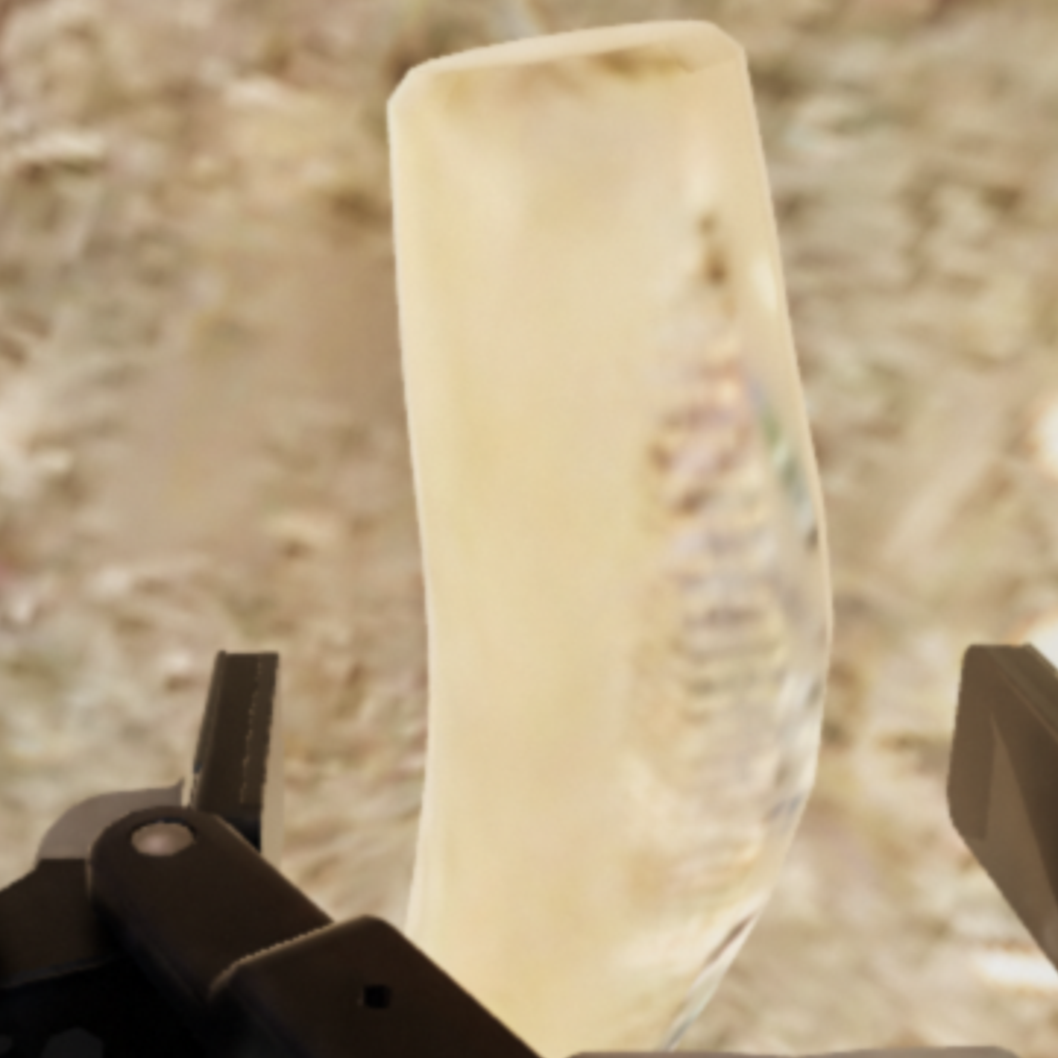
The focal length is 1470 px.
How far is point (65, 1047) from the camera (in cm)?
10.9
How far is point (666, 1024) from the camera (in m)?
0.168
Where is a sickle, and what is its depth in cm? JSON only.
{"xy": [587, 909], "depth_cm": 15.9}
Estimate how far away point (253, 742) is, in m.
0.135
